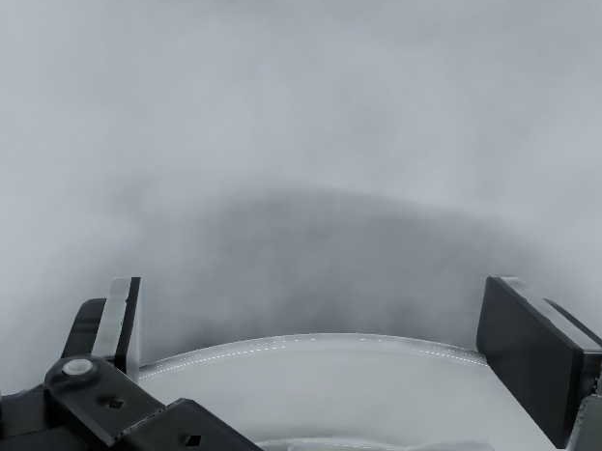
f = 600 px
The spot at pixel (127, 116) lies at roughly 15 cm from the camera.
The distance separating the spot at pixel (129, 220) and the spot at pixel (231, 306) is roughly 4 cm.
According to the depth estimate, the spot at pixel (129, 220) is 16 cm from the camera.
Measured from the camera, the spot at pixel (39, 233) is 16 cm away.
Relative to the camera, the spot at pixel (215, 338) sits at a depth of 18 cm.
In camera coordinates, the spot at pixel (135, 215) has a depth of 16 cm.
